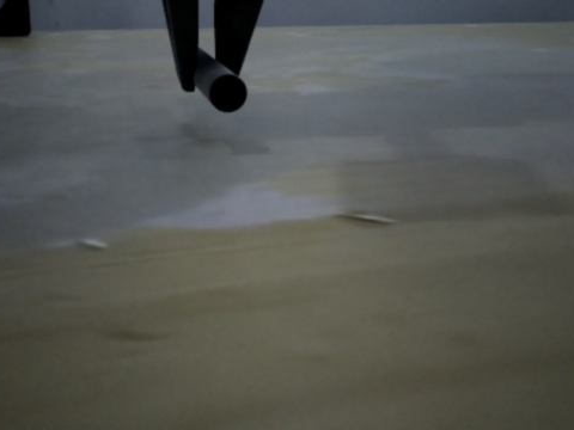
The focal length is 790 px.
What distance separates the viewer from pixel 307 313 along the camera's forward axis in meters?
0.118

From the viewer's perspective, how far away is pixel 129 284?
127 mm

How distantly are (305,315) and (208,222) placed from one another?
0.149 feet

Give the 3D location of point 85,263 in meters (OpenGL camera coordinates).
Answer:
(-0.035, -0.008, -0.135)

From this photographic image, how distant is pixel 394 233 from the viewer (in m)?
0.153

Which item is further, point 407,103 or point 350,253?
point 407,103

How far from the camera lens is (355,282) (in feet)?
0.426

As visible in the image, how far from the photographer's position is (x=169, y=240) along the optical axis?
14.6 cm

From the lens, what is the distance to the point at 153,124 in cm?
24.4

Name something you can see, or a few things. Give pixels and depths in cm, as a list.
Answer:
- black stick (229, 97): 20.0 cm

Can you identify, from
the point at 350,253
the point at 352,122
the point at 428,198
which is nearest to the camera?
the point at 350,253

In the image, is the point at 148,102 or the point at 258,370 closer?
the point at 258,370

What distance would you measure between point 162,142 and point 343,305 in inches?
4.51

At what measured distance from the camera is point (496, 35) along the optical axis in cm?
54.5

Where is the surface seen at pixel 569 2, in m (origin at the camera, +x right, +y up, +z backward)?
(0.256, 0.192, -0.720)

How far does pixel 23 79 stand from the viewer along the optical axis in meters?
0.324

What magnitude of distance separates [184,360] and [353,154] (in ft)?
0.389

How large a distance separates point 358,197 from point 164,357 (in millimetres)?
81
